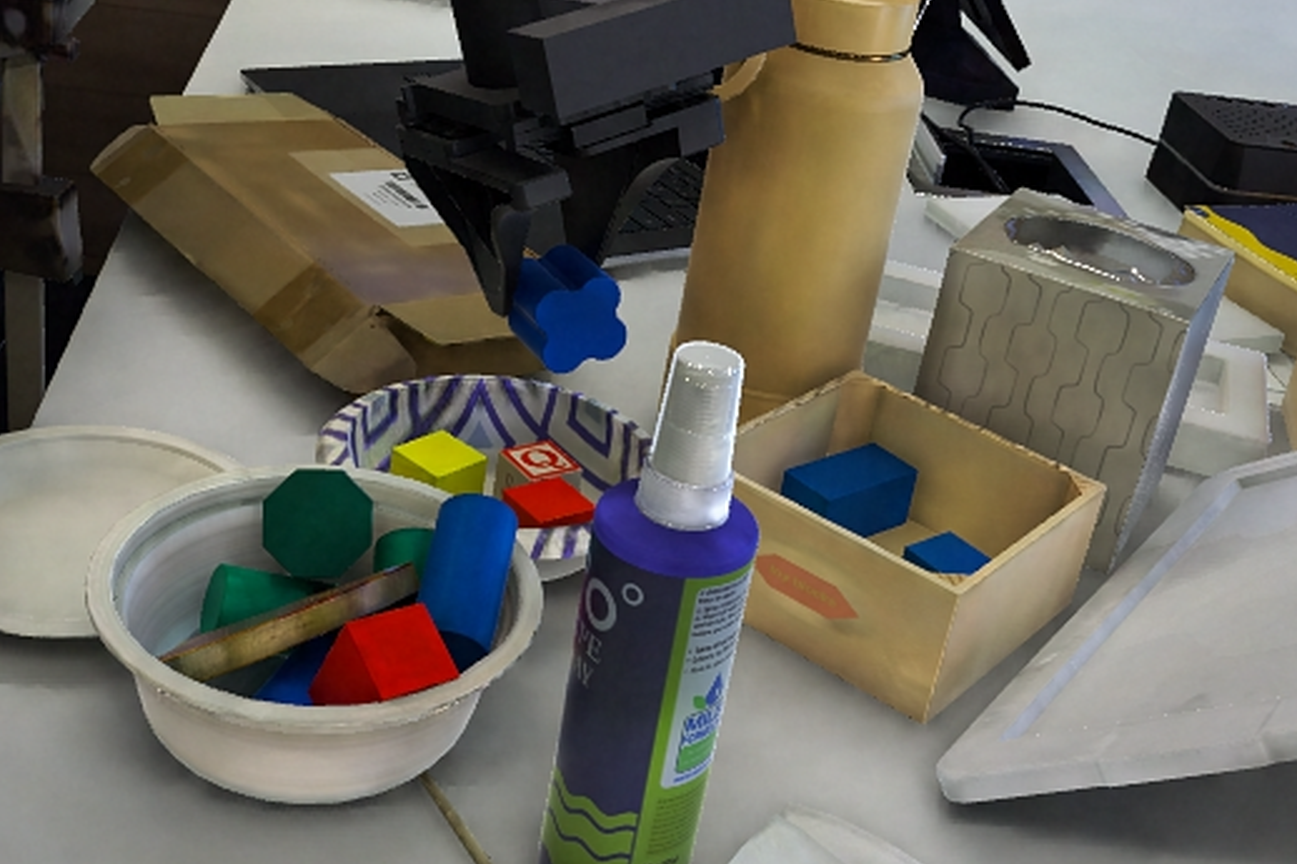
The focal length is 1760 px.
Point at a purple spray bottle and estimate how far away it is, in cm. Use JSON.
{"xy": [659, 730], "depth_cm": 53.1}
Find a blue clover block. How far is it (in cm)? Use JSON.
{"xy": [574, 334], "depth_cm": 67.6}
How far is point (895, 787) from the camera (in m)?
0.648
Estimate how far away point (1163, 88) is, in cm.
161.3
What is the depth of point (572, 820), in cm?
55.3
